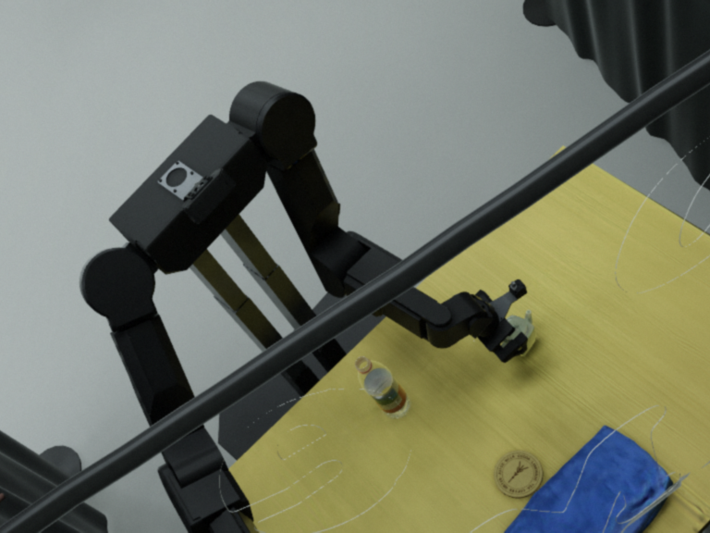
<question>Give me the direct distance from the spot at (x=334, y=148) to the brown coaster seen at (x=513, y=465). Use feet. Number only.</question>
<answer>5.9</answer>
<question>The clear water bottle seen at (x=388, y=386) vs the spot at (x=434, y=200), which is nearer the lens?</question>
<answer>clear water bottle seen at (x=388, y=386)</answer>
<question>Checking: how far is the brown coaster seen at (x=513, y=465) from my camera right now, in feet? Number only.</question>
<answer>6.5</answer>
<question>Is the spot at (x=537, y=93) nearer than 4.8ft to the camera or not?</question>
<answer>no</answer>
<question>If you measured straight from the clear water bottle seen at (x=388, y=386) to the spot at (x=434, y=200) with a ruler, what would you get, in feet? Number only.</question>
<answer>4.5</answer>
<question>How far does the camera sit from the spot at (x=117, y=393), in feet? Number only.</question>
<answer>10.9</answer>
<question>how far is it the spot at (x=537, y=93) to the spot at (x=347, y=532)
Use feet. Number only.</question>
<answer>6.1</answer>
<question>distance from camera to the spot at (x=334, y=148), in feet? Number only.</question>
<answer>11.7</answer>
